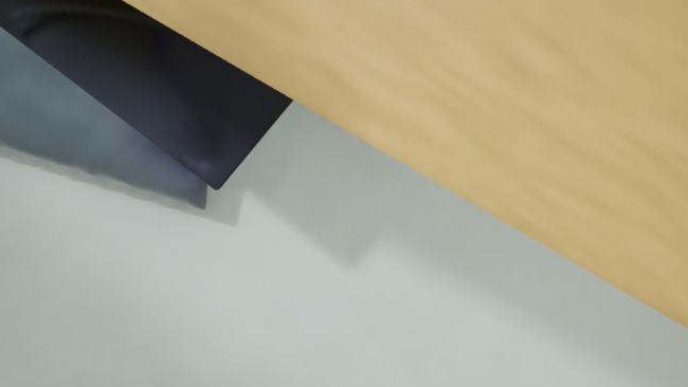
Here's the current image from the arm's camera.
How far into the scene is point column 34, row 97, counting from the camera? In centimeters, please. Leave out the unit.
49.1
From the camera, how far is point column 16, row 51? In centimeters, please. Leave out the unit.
48.5
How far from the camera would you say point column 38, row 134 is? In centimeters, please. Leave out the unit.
50.2
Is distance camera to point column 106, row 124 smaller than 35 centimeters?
No.
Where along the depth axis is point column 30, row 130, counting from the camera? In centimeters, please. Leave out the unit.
50.2
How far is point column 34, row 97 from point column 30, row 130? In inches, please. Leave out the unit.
0.8
